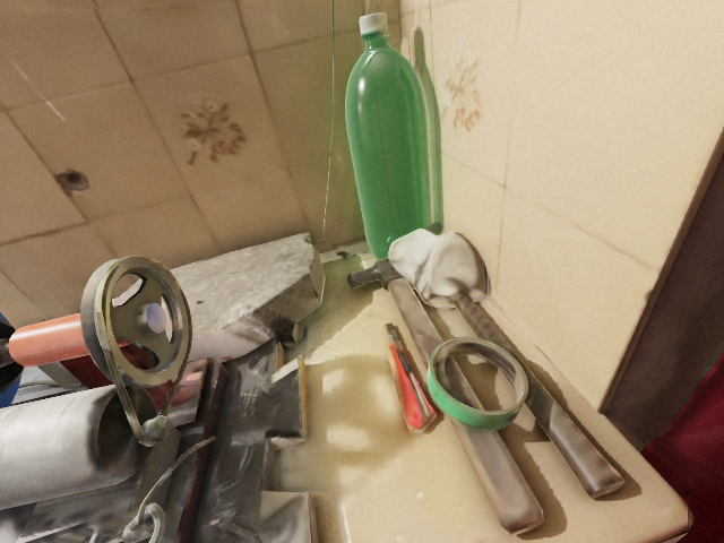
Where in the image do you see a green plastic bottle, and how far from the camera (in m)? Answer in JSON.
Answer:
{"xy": [401, 174], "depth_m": 0.424}

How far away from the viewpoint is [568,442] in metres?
0.25

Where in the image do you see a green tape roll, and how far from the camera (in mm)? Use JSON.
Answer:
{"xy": [499, 356], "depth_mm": 317}

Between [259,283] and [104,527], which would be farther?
[259,283]

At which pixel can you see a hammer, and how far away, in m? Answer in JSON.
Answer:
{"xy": [509, 498], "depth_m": 0.226}

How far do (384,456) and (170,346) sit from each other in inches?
8.68

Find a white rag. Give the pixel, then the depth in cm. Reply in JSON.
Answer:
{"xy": [419, 251], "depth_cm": 44.9}

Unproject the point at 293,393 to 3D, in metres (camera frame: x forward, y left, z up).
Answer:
(0.335, 0.072, -0.128)

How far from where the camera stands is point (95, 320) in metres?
0.22

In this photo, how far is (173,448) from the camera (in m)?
0.28

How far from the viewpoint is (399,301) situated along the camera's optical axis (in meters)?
0.42

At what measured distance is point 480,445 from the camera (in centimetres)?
25.8

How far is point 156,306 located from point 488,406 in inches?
12.47

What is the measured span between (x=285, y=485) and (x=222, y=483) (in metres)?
0.05

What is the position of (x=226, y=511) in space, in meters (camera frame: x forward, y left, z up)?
(0.255, 0.109, -0.193)

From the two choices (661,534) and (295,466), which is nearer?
(661,534)

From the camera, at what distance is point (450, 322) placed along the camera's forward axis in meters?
0.40

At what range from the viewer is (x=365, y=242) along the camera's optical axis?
23.29 inches

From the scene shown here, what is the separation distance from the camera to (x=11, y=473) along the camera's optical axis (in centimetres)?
19.8

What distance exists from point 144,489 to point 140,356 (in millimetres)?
109

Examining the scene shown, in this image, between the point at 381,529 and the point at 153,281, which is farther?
the point at 153,281
